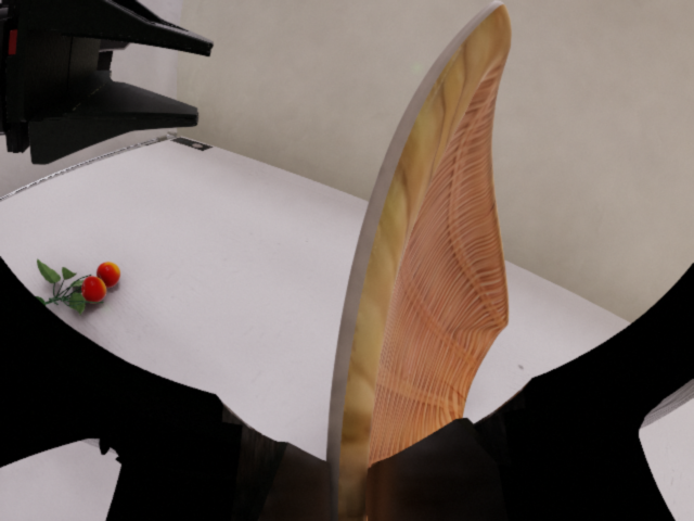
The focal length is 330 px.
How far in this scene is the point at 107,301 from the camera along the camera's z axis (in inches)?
9.43

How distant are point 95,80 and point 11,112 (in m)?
0.07

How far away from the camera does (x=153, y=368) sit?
204 millimetres

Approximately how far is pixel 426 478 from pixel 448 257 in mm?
151

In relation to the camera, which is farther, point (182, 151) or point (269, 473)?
point (182, 151)

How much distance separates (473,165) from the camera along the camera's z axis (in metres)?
0.12

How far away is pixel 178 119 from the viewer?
0.11 m

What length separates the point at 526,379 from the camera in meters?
0.27

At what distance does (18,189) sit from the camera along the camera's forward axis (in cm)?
36.7

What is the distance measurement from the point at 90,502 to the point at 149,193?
1.298 ft

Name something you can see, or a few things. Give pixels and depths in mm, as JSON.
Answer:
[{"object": "triangular dish", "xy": [429, 345], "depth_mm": 175}]

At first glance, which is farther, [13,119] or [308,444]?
[308,444]

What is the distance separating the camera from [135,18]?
7.8 cm

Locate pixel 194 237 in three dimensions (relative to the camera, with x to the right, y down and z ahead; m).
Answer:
(-0.171, -0.026, 0.344)

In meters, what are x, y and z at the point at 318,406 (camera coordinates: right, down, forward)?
(-0.020, 0.102, 0.214)

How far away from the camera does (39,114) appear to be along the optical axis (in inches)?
3.43

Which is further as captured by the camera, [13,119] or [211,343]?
[211,343]

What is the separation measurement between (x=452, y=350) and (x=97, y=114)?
0.736 feet
